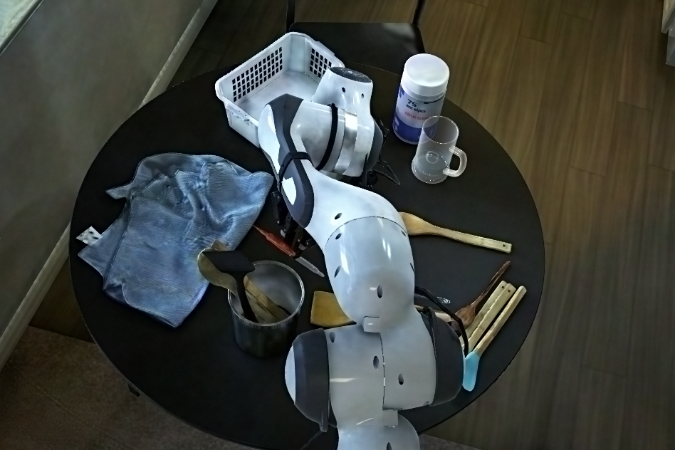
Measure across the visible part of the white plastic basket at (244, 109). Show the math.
Real size ~ 30.2 cm
Edges: (229, 123), (317, 41)
Size in pixels = sqrt((317 - 229)**2 + (123 - 41)**2) = 120 px
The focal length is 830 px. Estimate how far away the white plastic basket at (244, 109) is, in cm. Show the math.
Depth = focal length * real size / size in pixels = 830 * 30.2 / 120 = 208.9 cm
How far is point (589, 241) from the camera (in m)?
2.949
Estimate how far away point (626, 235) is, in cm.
299.6
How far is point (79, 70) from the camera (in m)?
2.289
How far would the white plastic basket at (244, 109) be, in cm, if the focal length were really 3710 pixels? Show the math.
Depth = focal length * real size / size in pixels = 3710 * 30.2 / 120 = 933.7 cm
